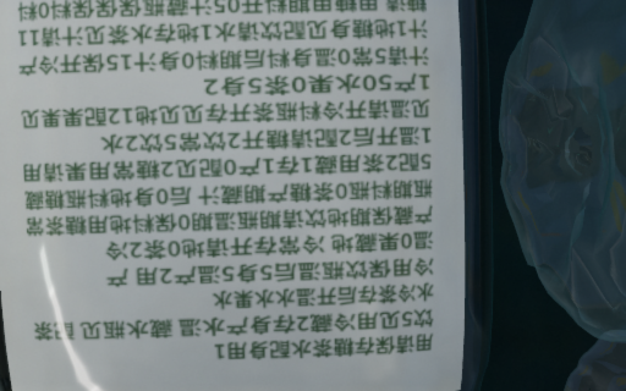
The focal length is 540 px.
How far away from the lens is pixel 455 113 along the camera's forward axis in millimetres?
53

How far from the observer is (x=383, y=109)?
5.2cm

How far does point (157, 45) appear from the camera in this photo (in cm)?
5.1

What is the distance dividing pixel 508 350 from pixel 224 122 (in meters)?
0.089

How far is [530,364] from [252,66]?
9.5 cm

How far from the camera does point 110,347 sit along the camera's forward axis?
0.053 meters

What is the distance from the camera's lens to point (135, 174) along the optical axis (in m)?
0.052

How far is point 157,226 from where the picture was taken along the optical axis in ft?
0.170

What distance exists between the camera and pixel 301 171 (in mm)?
52

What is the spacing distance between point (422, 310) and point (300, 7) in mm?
32

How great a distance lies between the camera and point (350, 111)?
0.170ft

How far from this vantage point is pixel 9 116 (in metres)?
0.052

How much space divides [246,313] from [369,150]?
0.020m

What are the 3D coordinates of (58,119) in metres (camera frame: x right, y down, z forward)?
(-0.024, -0.007, 0.052)

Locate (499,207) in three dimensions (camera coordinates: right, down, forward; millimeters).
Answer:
(39, 2, 113)

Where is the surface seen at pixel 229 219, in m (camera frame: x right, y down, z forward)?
(-0.008, 0.002, 0.052)

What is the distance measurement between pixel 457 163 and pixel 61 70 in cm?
3.9
